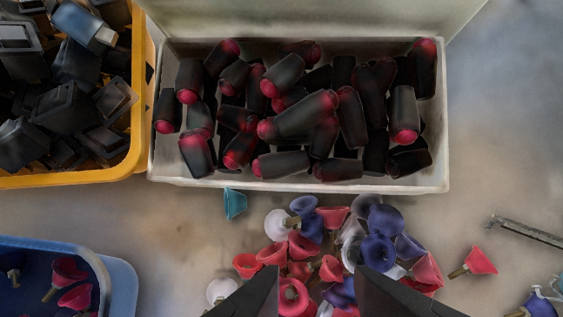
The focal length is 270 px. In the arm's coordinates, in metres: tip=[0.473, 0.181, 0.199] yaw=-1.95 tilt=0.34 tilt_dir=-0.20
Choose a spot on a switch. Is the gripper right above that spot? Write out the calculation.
Switch: pixel (24, 64)
Where the gripper would land: (310, 254)
Error right in the picture ≈ -0.173 m
Error up in the picture ≈ 0.117 m
Picture right, in the arm's axes = (cos(yaw), sin(yaw)) = (cos(-1.95), sin(-1.95)) = (-0.370, -0.929)
Picture up, in the arm's axes = (-sin(yaw), cos(yaw)) = (0.929, -0.370)
Move = error right * picture right + error up * picture up = -0.173 * (-0.370, -0.929) + 0.117 * (0.929, -0.370) = (0.173, 0.117) m
Goal = tip + move = (0.473, 0.181) + (0.173, 0.117) = (0.646, 0.298) m
Length of the move = sqrt(0.173^2 + 0.117^2) = 0.209 m
Lined up (within 0.02 m)? 0.209 >= 0.02, so no
